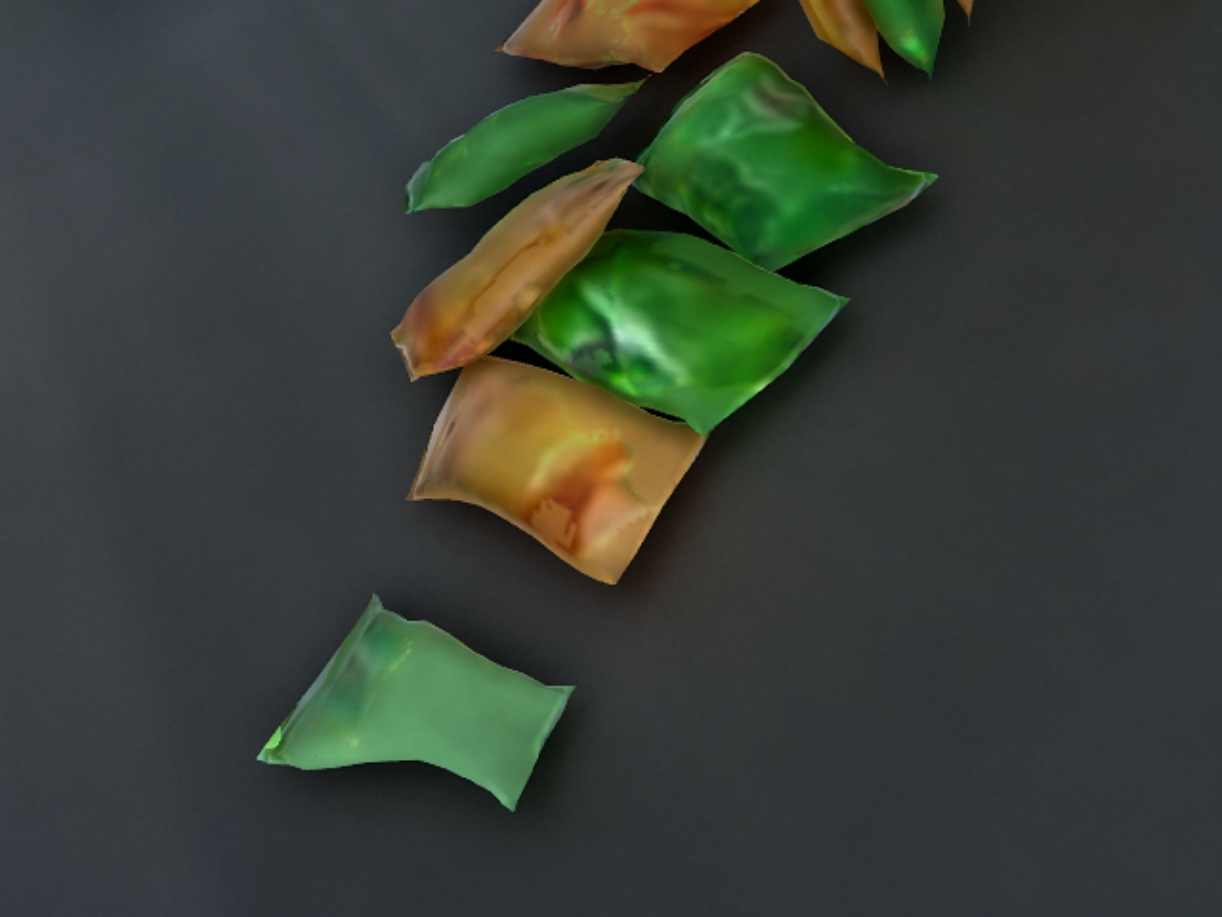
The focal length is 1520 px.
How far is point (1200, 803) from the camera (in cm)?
16.1
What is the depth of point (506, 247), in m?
0.238
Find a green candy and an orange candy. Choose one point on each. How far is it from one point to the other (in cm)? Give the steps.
Green candy: at (688, 360), depth ≈ 21.6 cm
Orange candy: at (573, 497), depth ≈ 21.1 cm
Gap in the image plane ≈ 2.5 cm
Depth gap = 21.6 − 21.1 = 0.5 cm
Straight-line distance = √(gap in the image plane² + depth gap²) = √(2.5² + 0.5²) = 2.5 cm
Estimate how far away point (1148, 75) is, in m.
0.218
